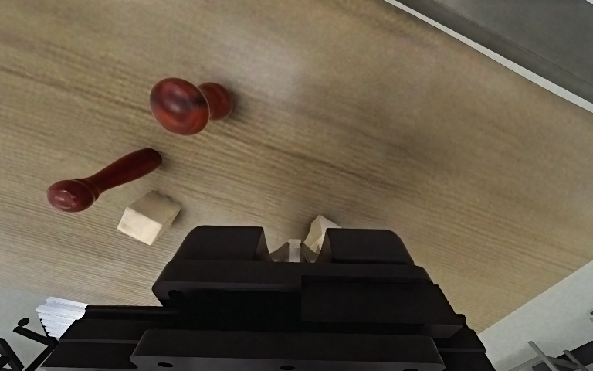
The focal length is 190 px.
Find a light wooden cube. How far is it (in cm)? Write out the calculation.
Location: (160, 210)
Edges: (128, 205), (168, 227)
Span in the image = √((168 - 128)² + (227 - 205)²) = 46 px
Actual span ≈ 3.7 cm
Depth = focal length × actual span / span in the image = 190 × 3.7 / 46 = 15.3 cm
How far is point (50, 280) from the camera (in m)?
0.241
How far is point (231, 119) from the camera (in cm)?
14.6
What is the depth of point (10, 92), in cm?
14.1
